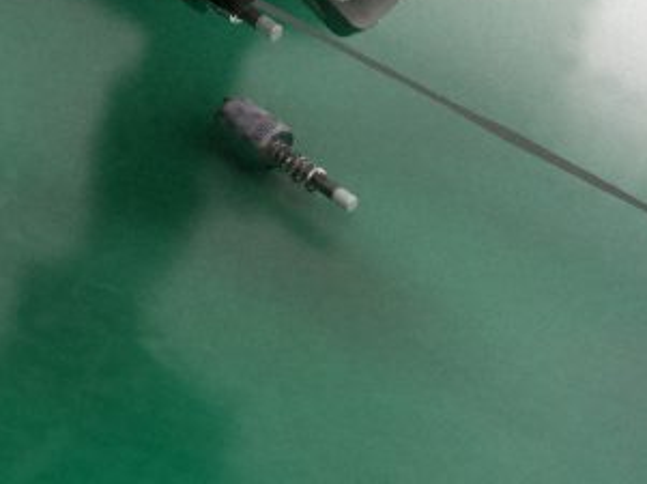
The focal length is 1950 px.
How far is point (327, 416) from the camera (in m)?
0.691
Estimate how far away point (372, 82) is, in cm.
109.8
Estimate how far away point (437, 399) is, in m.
0.741
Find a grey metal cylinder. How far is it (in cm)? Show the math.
Position in the image: (241, 121)
Opposite edges: (235, 152), (264, 112)
Apparent size = √((264 − 235)² + (152 − 112)²) = 49 px
Physical size ≈ 2.3 cm
Distance = focal length × physical size / apparent size = 1950 × 2.3 / 49 = 91.5 cm
